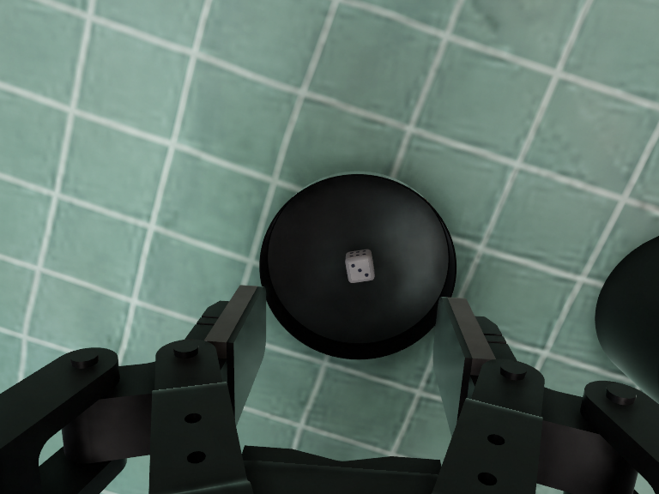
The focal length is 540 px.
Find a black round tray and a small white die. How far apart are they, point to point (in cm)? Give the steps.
Black round tray: at (324, 308), depth ≈ 24.8 cm
Small white die: at (359, 272), depth ≈ 23.0 cm
Gap in the image plane ≈ 2.3 cm
Depth gap = 24.8 - 23.0 = 1.8 cm
Distance = √(gap in the image plane² + depth gap²) = √(2.3² + 1.8²) = 2.9 cm
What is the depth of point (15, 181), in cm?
24.2
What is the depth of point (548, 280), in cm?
24.1
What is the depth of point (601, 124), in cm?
22.0
